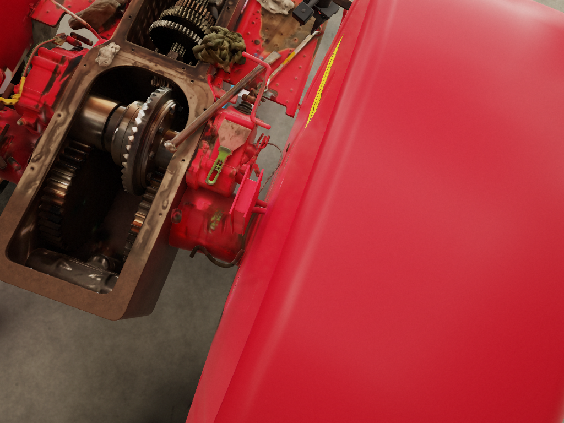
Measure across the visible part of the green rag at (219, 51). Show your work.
Actual span: about 11.0 cm
Endpoints: (213, 67), (229, 31)
Apparent span = sqrt((229 - 213)^2 + (67 - 31)^2) = 39 px
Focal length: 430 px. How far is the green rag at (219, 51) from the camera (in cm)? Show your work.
Depth = focal length * actual span / apparent span = 430 * 11.0 / 39 = 121.3 cm
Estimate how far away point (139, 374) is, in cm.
185.4
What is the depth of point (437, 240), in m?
0.483
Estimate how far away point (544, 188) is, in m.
0.510
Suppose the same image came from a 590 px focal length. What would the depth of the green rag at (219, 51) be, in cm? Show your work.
Depth = focal length * actual span / apparent span = 590 * 11.0 / 39 = 166.4 cm
